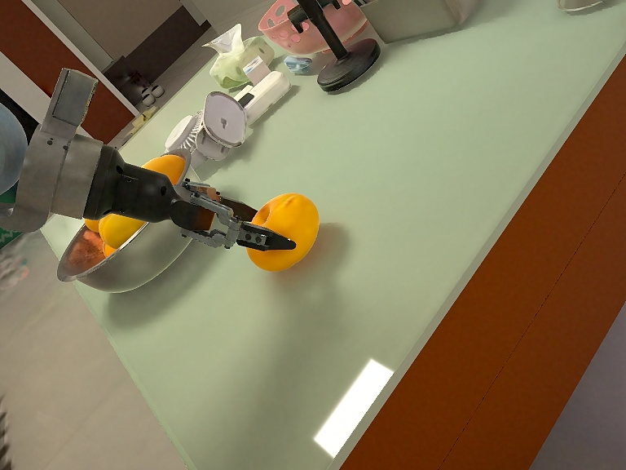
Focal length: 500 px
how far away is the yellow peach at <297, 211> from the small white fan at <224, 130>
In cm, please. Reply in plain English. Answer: The 3D distance between the small white fan at <224, 130> and the yellow peach at <297, 211> comes to 41.0 cm.
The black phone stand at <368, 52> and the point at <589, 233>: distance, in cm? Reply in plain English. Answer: The Euclidean distance from the black phone stand at <368, 52> to the point at <589, 233> measures 41.4 cm.
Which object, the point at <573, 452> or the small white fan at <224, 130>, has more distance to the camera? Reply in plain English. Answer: Checking the point at <573, 452> against the small white fan at <224, 130>, the farther from the camera turns out to be the small white fan at <224, 130>.
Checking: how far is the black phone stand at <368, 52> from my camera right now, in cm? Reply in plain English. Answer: From where the picture was taken, the black phone stand at <368, 52> is about 76.9 cm away.
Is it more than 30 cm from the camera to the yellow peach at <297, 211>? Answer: yes
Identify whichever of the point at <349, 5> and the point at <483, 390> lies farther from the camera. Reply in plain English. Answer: Comparing the point at <483, 390> and the point at <349, 5>, the more distant object is the point at <349, 5>.
